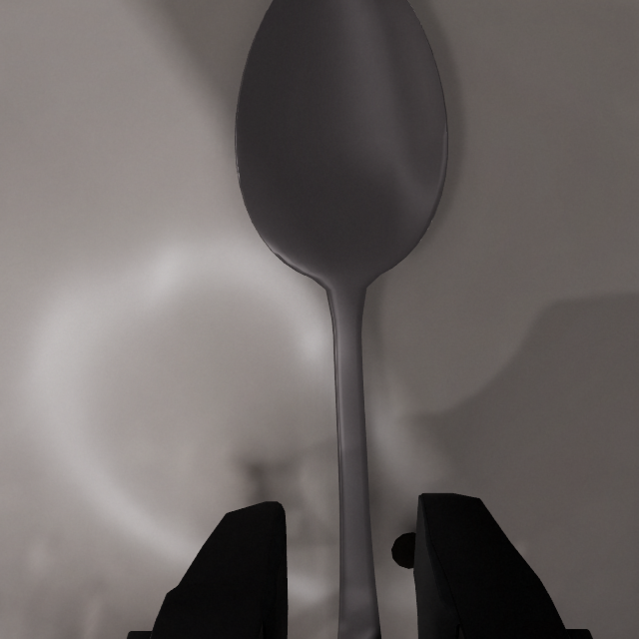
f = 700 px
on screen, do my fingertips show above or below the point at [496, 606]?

The fingertips appear above the point at [496, 606] in the image.

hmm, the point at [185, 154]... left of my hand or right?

Left, I think.

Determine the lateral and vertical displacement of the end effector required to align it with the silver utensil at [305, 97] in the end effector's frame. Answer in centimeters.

It's 0.9 centimetres left and 7.9 centimetres up.

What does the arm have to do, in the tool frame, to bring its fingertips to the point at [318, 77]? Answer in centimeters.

You'd move 0.7 centimetres left, 8.3 centimetres up and 2.3 centimetres forward.

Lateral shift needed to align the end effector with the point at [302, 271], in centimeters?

1.0 centimetres left.

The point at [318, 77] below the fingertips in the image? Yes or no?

No.

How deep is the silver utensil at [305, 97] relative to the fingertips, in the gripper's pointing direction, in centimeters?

Approximately 2.2 centimetres.

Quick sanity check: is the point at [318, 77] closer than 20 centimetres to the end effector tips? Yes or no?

yes

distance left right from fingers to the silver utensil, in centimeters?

0.9 centimetres left or so.

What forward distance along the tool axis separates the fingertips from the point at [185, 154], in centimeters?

Close to 2.0 centimetres.

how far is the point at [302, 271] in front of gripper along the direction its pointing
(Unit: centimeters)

I'd say 1.2 centimetres.

